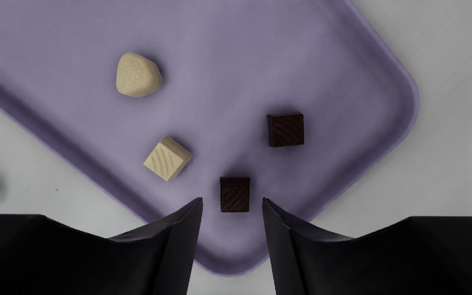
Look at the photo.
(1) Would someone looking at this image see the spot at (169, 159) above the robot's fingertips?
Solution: yes
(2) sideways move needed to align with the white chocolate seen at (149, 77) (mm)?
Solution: 57 mm to the left
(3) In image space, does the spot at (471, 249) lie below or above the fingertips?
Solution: below
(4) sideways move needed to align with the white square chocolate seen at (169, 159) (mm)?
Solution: 47 mm to the left
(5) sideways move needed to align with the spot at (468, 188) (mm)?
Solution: 211 mm to the right
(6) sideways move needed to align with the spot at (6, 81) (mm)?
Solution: 174 mm to the left
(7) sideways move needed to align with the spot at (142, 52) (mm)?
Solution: 67 mm to the left
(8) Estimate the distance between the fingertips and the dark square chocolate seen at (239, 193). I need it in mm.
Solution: around 8 mm
